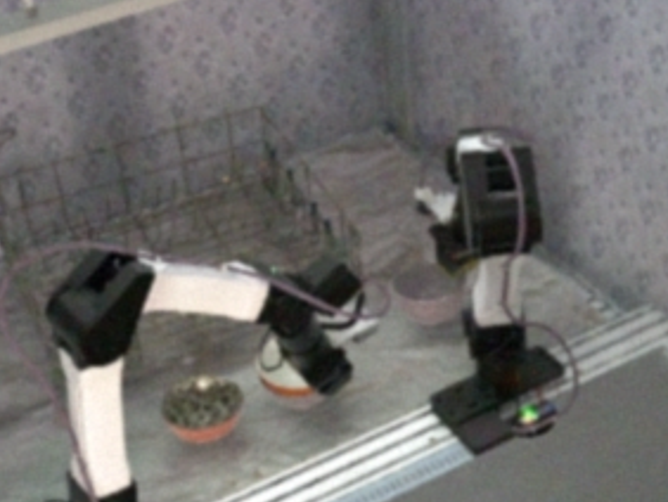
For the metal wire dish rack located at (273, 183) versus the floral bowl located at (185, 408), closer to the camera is the floral bowl.
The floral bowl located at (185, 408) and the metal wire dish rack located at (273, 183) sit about 1.9 feet from each other.
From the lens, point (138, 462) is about 6.6 feet away.
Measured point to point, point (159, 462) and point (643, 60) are 2.9 feet apart.
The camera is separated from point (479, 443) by 6.4 feet.
